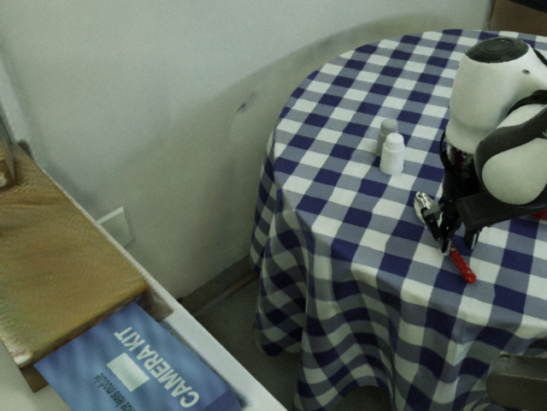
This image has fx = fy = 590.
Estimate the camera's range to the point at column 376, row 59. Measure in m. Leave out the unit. 1.41
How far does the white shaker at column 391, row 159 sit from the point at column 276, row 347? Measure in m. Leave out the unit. 0.55
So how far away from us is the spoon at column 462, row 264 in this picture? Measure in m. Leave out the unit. 0.92
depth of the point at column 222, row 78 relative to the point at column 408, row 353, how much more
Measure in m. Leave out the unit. 0.44
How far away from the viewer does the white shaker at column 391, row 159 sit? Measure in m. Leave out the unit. 1.08
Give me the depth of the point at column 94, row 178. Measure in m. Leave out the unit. 1.30
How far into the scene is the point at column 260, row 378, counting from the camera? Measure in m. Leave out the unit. 1.64
